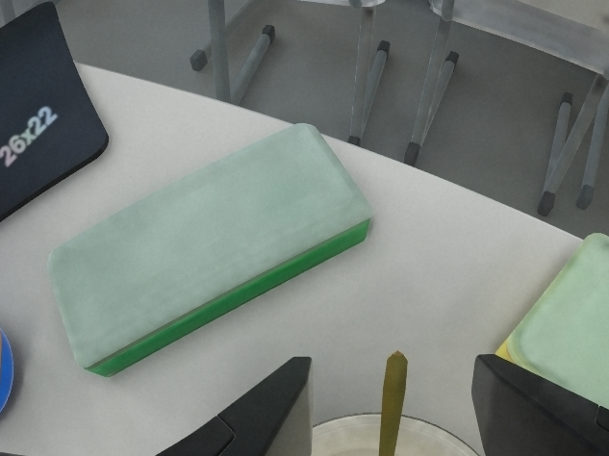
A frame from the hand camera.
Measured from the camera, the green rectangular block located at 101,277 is 8.7in away.
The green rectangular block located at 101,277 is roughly 2.8in across.
